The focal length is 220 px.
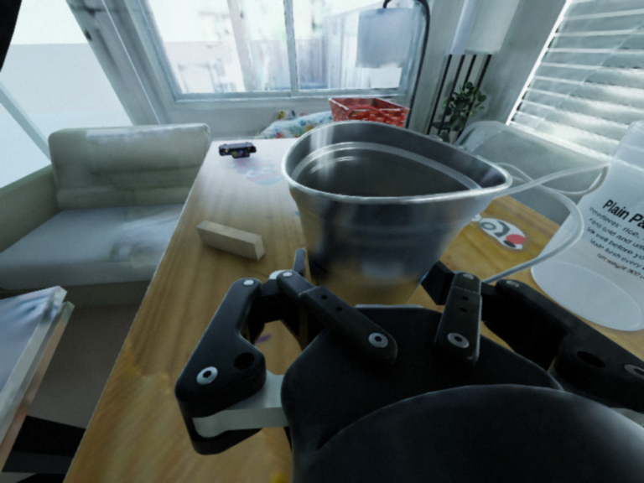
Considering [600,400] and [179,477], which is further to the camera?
[179,477]

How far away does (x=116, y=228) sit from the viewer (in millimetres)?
1200

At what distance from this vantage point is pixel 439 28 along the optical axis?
139.8 cm

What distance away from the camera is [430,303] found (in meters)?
0.203

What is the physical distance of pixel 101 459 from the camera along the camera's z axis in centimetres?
12.1

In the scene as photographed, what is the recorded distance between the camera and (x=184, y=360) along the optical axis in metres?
0.161

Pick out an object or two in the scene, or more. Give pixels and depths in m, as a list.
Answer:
- small wooden block [246, 245]: 0.228 m
- silver cup [384, 219]: 0.070 m

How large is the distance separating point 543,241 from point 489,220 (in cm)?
6.1

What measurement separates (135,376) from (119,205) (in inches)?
66.24

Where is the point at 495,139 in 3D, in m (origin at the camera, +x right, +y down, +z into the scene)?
(0.947, -0.554, 1.191)

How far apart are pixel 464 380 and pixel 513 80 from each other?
6.399 feet

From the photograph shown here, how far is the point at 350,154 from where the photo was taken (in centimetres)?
14.2

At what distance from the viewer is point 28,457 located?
0.542 metres

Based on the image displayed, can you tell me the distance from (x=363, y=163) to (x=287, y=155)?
0.209 ft

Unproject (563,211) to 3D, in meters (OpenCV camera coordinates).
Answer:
(0.944, -0.116, 0.854)

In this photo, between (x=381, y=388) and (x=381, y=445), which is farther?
(x=381, y=388)

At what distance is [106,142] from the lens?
1332 millimetres

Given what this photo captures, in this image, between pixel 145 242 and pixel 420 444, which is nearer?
pixel 420 444
